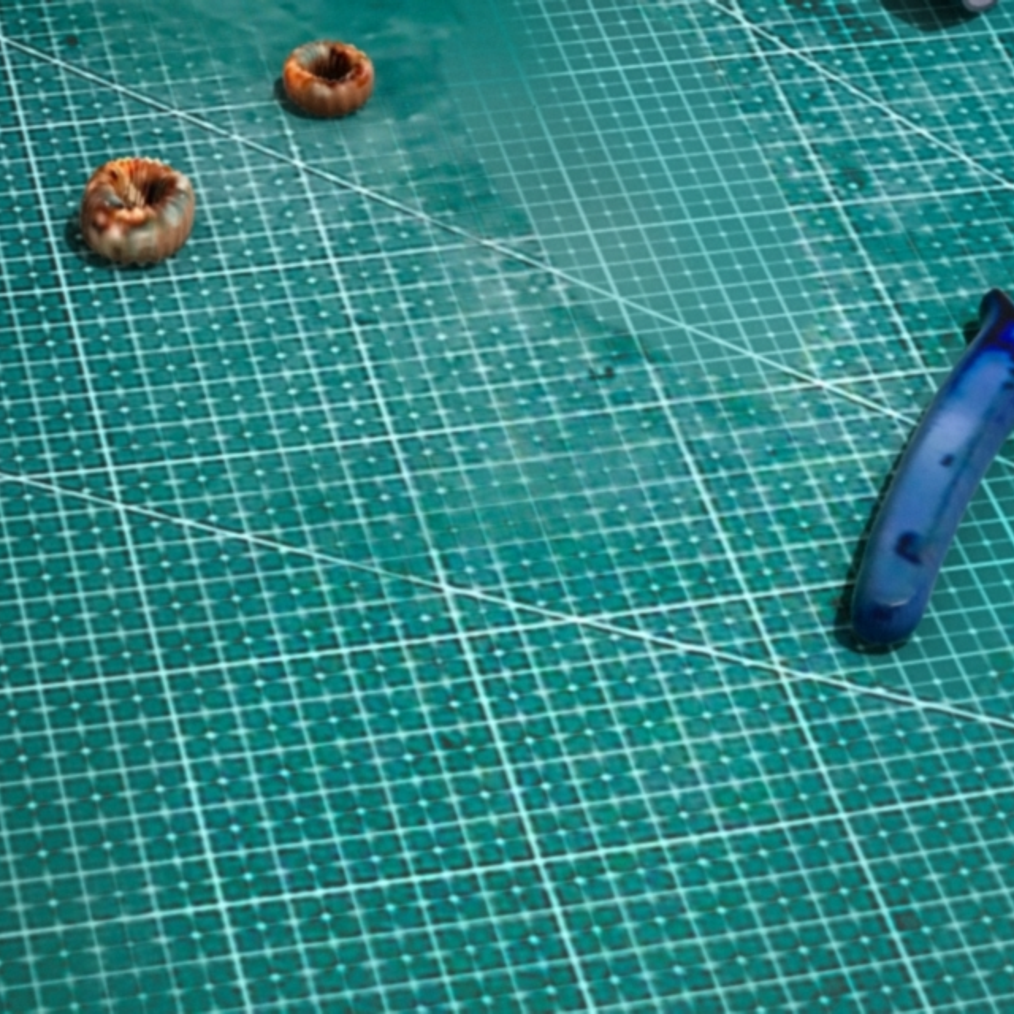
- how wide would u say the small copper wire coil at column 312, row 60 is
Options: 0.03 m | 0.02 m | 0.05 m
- 0.02 m
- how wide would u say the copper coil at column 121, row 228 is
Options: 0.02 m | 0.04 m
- 0.02 m
